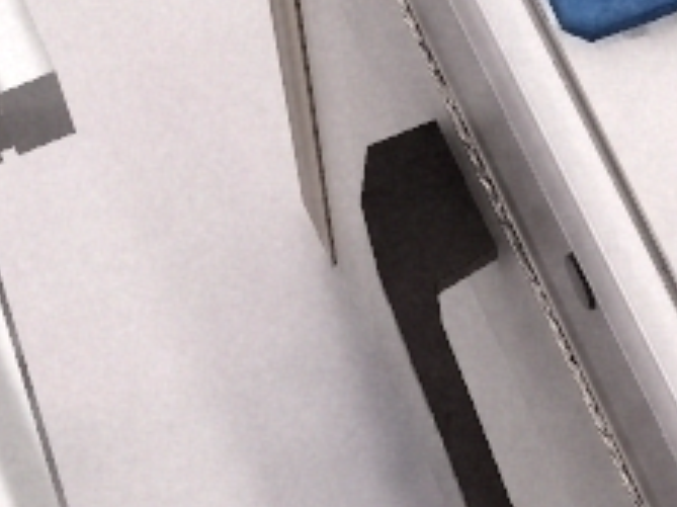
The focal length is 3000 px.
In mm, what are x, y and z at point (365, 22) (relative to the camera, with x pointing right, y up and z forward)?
(6, 52, 678)

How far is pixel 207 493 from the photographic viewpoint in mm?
976

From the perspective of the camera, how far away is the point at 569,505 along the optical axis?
69.9 centimetres

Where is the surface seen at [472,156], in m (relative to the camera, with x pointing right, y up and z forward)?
(0.027, 0.020, 0.604)

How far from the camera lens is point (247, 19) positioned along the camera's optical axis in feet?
3.398

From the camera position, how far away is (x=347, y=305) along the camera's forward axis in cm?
99.7

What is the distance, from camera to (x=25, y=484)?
363 millimetres

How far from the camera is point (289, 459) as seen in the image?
3.210 feet

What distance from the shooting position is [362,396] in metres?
0.985

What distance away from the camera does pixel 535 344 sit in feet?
2.047

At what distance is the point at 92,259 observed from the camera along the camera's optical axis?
1.007 meters
